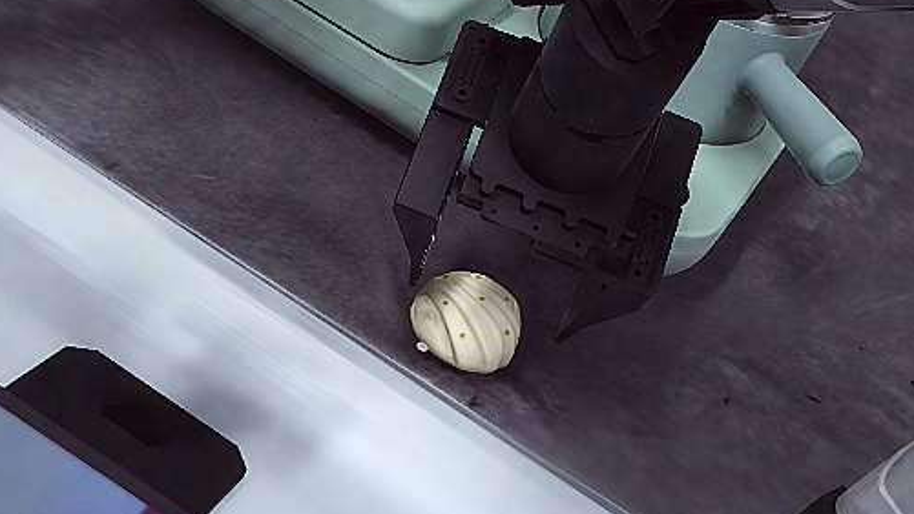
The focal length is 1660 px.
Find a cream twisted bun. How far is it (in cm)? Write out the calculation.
Pixel: (458, 325)
Endpoints: (416, 295), (517, 344)
Span in pixels = √((517 − 416)² + (344 − 295)²) = 112 px
Actual span ≈ 5.6 cm
Distance = focal length × actual span / span in pixels = 1660 × 5.6 / 112 = 83.0 cm
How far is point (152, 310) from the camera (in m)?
0.78
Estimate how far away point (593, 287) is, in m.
0.78
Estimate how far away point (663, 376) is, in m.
0.89
